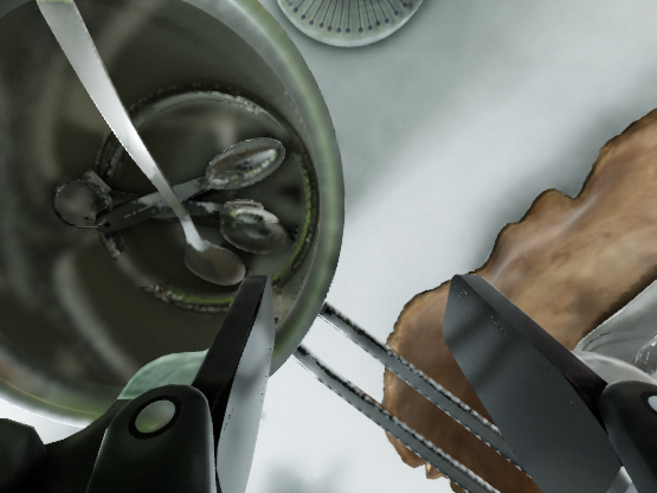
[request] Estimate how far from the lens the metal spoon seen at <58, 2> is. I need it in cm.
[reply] 9.7
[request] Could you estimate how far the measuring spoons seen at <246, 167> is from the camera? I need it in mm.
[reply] 193
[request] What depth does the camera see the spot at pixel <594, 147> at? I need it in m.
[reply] 0.201
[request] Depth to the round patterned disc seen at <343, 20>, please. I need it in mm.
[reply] 177
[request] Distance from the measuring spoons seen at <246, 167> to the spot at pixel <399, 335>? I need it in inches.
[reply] 5.6
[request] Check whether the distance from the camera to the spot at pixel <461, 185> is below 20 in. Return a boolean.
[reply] true
